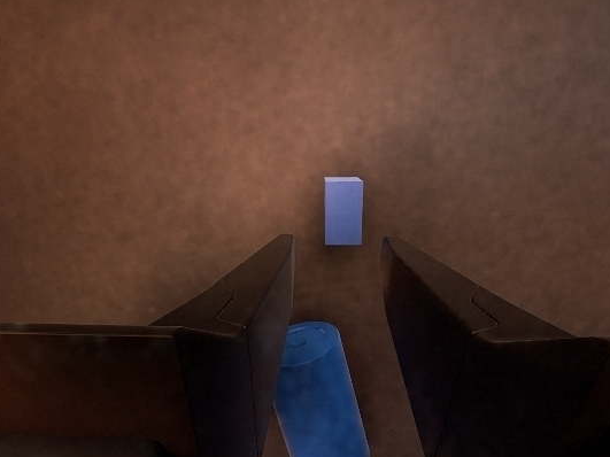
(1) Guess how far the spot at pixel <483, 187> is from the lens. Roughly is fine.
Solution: 6 inches
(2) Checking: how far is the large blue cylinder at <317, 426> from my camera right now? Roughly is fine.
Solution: 5 inches
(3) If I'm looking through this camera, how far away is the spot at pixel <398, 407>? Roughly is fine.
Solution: 7 inches
